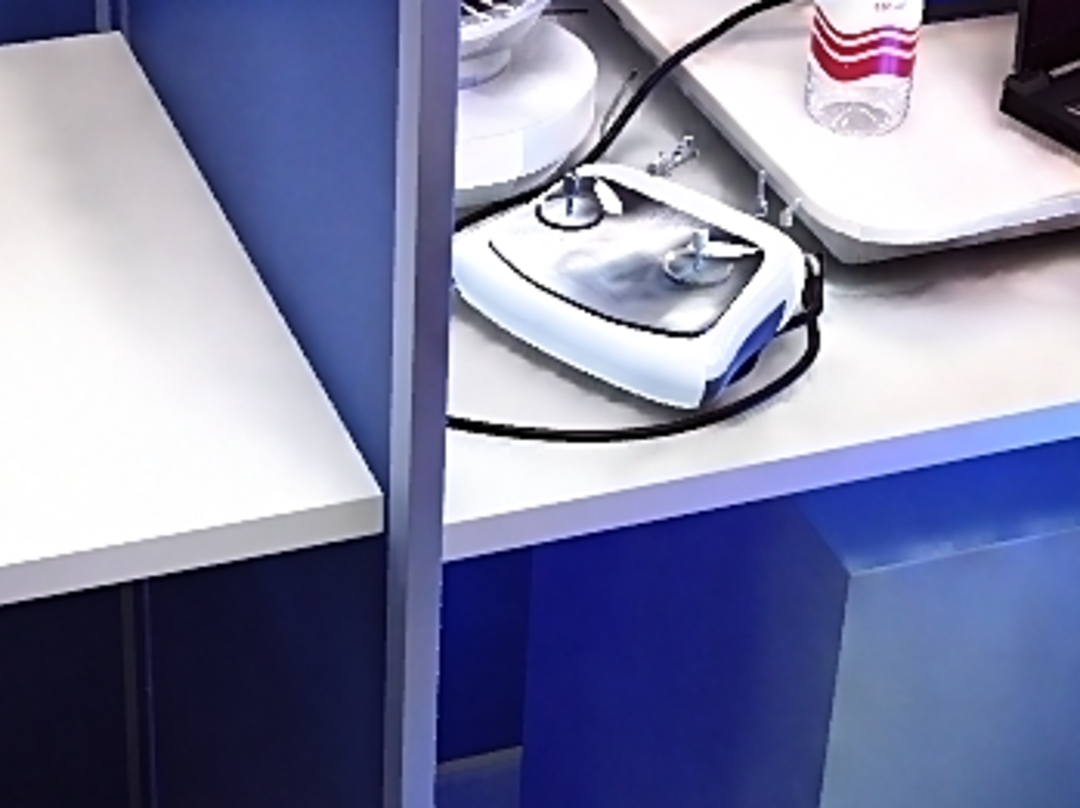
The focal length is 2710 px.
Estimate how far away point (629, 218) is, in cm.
153.8
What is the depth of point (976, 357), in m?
1.53
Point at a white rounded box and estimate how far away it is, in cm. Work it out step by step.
Position in the image: (620, 308)
Edge pixels: (534, 201), (782, 325)
Size in the image = sqrt((782 - 534)^2 + (325 - 201)^2) = 277 px
Actual size: about 16.0 cm
Depth = focal length * actual size / size in the image = 2710 * 16.0 / 277 = 156.5 cm
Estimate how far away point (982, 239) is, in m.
1.64
